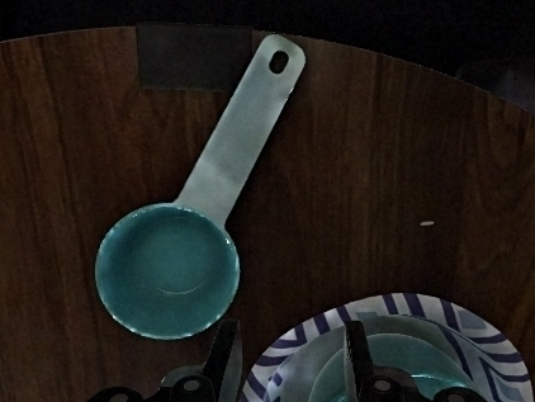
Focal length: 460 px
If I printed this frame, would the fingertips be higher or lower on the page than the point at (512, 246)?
lower

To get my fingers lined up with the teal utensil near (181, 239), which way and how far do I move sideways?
left by 5.6 cm

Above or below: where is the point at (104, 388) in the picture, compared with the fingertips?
below

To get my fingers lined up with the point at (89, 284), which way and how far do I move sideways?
left by 10.6 cm

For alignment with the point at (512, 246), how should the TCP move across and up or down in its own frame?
right by 11.4 cm, up by 1.4 cm

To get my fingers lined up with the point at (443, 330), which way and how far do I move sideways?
right by 7.7 cm

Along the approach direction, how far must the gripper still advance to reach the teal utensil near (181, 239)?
6.0 cm

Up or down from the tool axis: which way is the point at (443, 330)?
down

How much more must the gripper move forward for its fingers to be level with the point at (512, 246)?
7.4 cm

